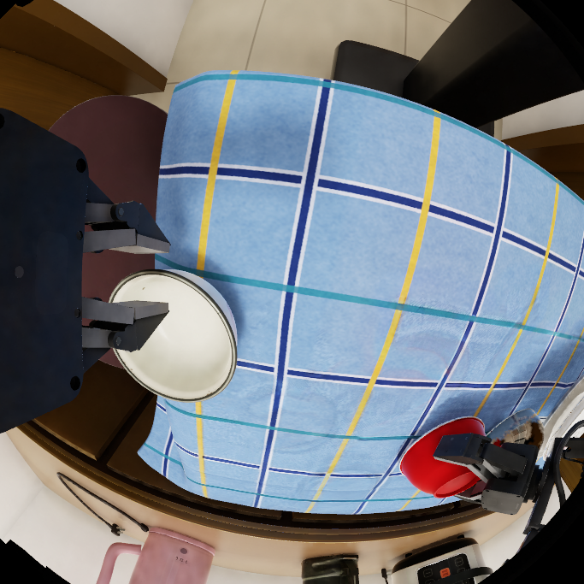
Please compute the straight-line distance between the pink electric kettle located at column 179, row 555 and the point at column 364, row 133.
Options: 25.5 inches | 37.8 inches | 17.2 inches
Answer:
25.5 inches
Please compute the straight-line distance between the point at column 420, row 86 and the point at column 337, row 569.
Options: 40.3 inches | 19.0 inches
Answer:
40.3 inches
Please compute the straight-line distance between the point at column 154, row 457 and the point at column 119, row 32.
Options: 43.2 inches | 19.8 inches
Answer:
43.2 inches
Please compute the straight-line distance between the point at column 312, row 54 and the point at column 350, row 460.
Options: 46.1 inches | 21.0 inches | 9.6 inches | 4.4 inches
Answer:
46.1 inches
